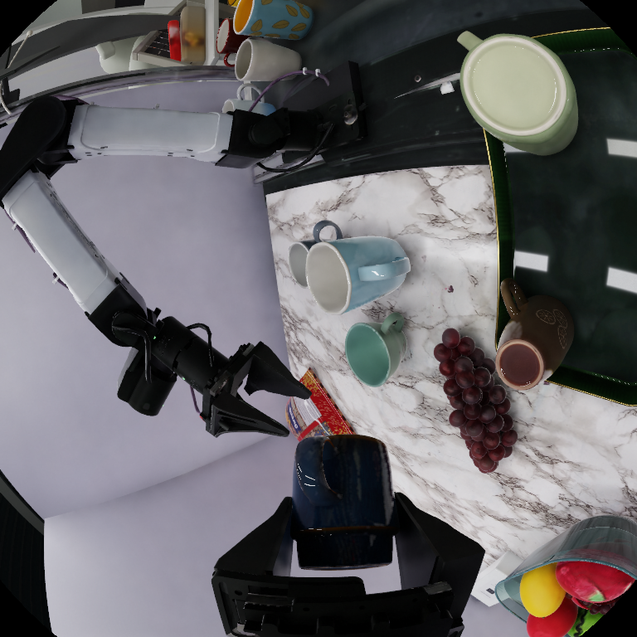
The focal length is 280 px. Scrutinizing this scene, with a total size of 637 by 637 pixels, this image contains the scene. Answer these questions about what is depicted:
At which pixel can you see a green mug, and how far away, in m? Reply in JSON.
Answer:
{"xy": [507, 102], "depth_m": 0.115}

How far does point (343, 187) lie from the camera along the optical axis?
0.394 metres

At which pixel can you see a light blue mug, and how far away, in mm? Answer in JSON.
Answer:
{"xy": [339, 284], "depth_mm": 358}

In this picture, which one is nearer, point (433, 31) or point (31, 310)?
point (433, 31)

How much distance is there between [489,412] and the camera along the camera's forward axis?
25.7 cm

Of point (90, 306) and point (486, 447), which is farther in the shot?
point (486, 447)

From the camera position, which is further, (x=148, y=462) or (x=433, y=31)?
(x=148, y=462)

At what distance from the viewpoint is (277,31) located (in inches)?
11.26

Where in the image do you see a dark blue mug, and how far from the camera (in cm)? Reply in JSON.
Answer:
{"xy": [345, 465], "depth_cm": 14.3}

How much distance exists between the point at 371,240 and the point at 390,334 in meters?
0.121

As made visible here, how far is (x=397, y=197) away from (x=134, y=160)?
559 millimetres

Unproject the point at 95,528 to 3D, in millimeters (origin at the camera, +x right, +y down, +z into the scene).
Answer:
(-628, 592, 463)

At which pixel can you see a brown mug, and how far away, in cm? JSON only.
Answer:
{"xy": [536, 359], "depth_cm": 16.0}

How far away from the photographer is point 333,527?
114mm

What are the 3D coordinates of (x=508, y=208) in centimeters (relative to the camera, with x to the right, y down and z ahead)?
(17.8, -10.3, 21.0)

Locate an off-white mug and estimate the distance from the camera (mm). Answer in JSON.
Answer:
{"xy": [250, 55], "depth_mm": 341}

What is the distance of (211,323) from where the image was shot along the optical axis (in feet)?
2.202

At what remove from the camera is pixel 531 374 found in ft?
0.542

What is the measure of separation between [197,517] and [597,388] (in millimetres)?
837

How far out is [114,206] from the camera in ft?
1.544

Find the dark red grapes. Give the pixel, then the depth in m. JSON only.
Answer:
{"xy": [454, 363], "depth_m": 0.279}

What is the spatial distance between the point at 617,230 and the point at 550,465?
0.267 meters

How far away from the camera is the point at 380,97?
0.910ft
